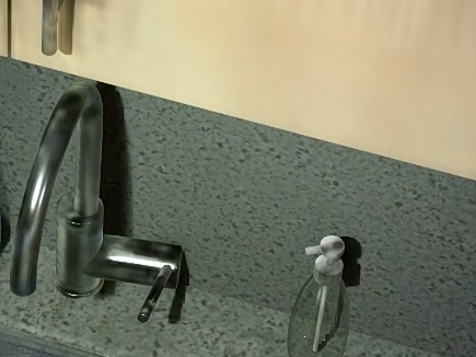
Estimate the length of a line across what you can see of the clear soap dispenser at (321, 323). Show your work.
True size ~ 6.1 cm
Edges: (290, 317), (348, 329)
Size in the image = sqrt((348 - 290)**2 + (329 - 317)**2) = 59 px
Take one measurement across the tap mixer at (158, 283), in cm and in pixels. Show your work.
True size ~ 3.0 cm
Edges: (148, 281), (177, 287)
Size in the image = sqrt((177 - 148)**2 + (287 - 281)**2) = 30 px
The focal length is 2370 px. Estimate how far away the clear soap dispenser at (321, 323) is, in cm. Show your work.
Distance from the camera = focal length * true size / size in the image = 2370 * 6.1 / 59 = 245.0 cm
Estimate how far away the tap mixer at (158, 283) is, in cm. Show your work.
Distance from the camera = focal length * true size / size in the image = 2370 * 3.0 / 30 = 237.0 cm
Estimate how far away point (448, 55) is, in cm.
175.8
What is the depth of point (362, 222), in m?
2.35
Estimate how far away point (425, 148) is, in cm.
183.7
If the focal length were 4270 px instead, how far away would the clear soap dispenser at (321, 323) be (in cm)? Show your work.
Distance from the camera = focal length * true size / size in the image = 4270 * 6.1 / 59 = 441.5 cm
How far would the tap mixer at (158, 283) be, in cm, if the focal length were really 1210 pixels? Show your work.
Distance from the camera = focal length * true size / size in the image = 1210 * 3.0 / 30 = 121.0 cm
